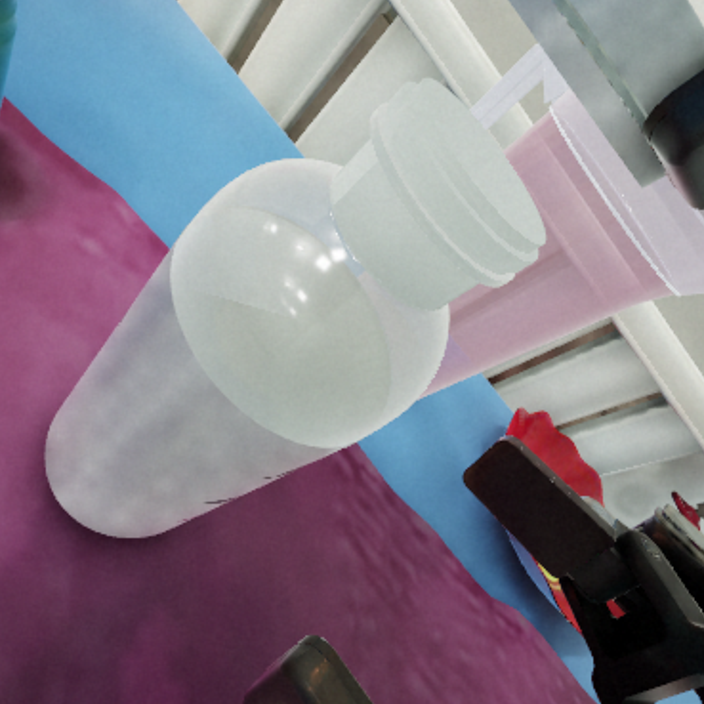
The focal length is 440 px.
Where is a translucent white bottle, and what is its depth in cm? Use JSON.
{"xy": [268, 264], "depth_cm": 7.5}
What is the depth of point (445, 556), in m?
0.29
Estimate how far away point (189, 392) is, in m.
0.09
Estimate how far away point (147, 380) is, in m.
0.10
